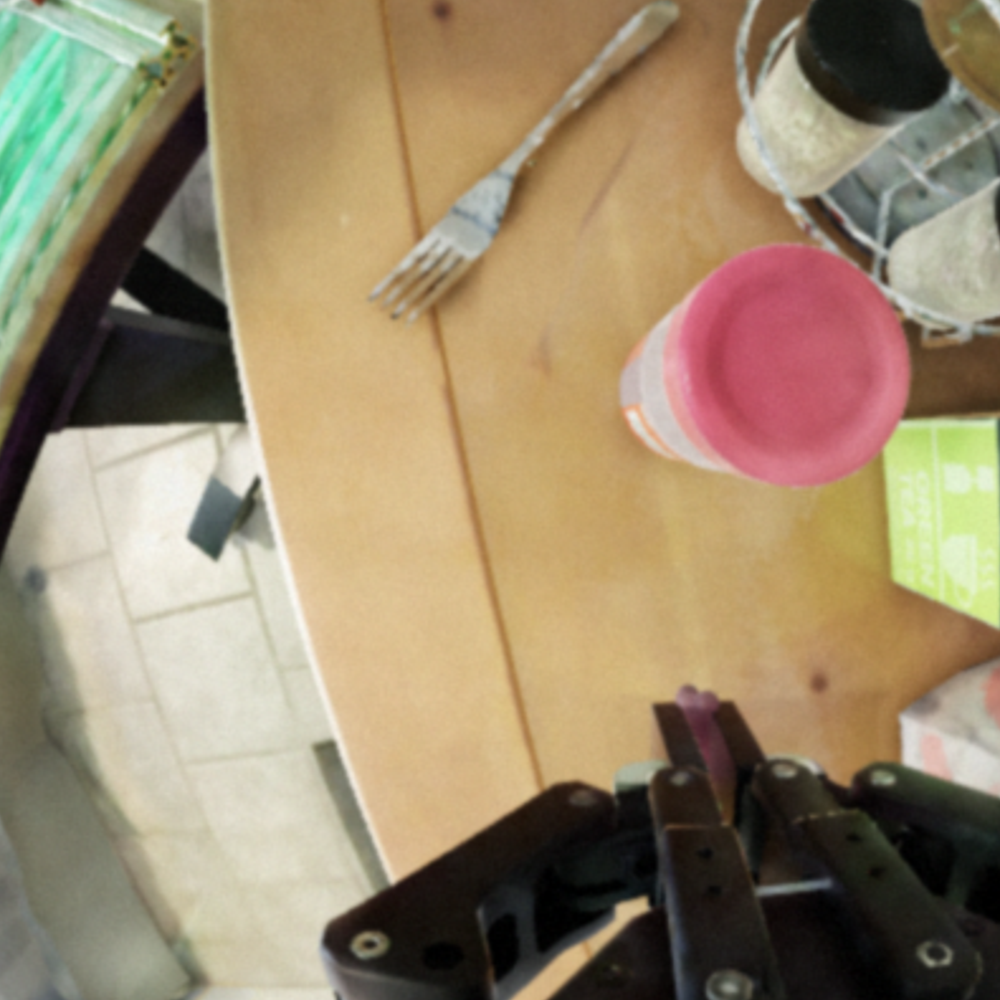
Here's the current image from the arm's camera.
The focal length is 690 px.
1. Need the vertical delta between the gripper's pointing axis and the fork in gripper coordinates.
Up 0.167 meters.
2. If the hand keeps moving straight where it points, how far until the fingertips are level with the fork?
Approximately 0.101 meters.
3. how much do we shift the wrist sideways to center the fingers on the fork
Left 0.061 meters.
